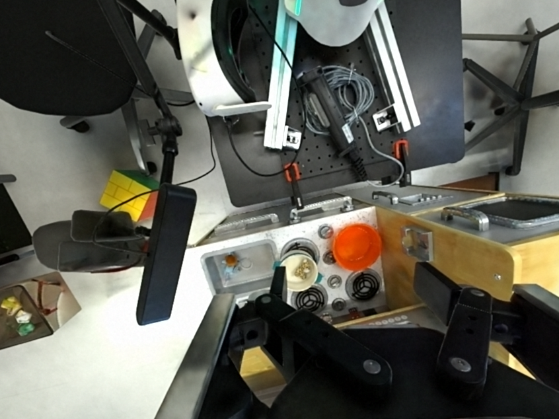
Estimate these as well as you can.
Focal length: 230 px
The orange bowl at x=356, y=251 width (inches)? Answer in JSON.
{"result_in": 6.1}
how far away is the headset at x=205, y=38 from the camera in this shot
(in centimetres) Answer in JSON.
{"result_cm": 33.3}
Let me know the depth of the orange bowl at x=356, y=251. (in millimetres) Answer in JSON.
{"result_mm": 773}
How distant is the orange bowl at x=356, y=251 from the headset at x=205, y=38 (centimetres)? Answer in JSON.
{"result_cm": 65.3}
